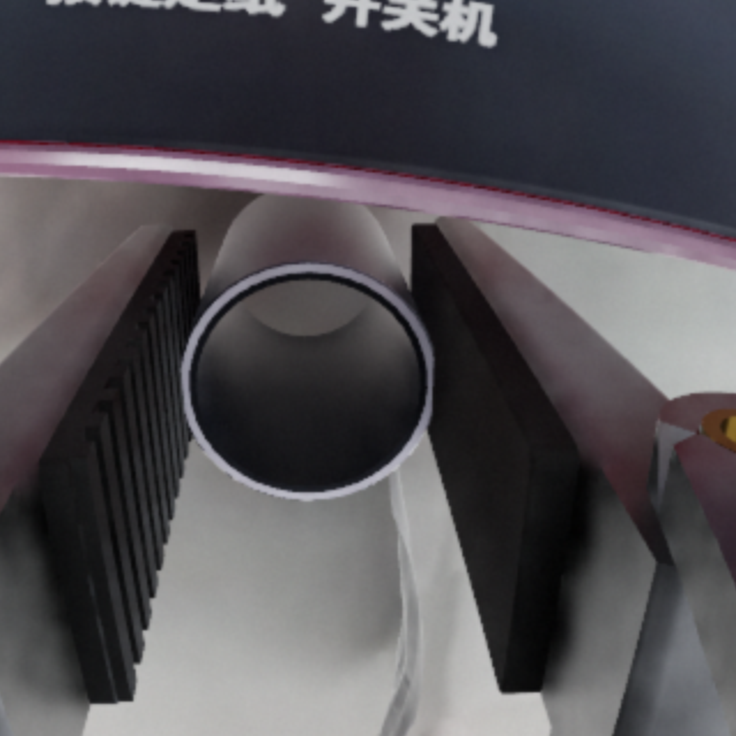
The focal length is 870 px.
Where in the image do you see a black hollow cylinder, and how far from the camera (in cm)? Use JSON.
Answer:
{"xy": [323, 442], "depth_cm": 10.7}

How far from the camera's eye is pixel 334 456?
0.338 feet

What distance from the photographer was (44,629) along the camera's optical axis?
48mm

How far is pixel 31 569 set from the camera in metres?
0.047

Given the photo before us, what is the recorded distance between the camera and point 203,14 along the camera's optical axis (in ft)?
0.119

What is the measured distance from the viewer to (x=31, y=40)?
0.036 meters

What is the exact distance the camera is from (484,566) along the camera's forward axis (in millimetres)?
66

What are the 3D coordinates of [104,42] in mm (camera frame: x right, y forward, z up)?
(-12, 36, 15)

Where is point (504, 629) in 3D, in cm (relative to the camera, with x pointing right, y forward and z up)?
(1.0, 5.8, -1.8)

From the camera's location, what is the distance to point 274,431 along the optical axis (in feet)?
0.357

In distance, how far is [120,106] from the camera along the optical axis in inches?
1.48

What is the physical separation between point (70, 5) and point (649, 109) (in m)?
0.027

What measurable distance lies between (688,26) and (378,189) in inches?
0.67
